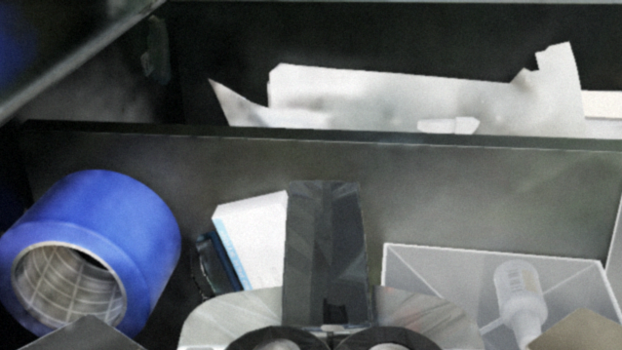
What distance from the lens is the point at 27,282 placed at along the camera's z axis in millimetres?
459

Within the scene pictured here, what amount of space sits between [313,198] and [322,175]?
0.358 metres

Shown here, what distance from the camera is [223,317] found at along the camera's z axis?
0.249 feet

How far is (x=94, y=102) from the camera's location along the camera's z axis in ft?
1.951

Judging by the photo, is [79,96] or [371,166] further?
[79,96]

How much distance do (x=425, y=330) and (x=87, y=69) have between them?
55.9 centimetres

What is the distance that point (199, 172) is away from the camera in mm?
466

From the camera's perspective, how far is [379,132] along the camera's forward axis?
0.450 meters

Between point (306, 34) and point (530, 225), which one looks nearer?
point (530, 225)

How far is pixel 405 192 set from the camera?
45.1 cm

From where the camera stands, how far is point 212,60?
2.641ft

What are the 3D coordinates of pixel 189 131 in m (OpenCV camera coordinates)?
(-0.086, -0.031, 0.459)

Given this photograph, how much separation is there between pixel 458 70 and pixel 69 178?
1.565ft

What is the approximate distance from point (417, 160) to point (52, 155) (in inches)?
10.39

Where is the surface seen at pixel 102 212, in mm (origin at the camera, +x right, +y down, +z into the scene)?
(-138, 25, 433)

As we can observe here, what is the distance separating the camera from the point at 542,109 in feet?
2.321

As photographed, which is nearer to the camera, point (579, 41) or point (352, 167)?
point (352, 167)
